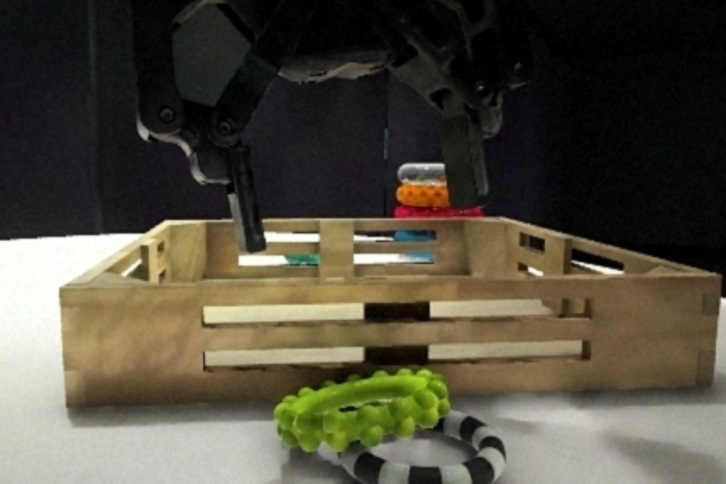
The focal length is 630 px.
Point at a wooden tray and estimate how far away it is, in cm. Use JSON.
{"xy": [481, 312], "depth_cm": 43.2}
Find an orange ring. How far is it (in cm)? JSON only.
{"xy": [437, 198], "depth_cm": 64.8}
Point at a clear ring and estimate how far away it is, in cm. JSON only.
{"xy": [434, 173], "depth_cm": 64.6}
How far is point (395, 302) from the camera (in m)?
0.280
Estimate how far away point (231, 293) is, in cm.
27.3
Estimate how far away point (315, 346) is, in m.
0.279
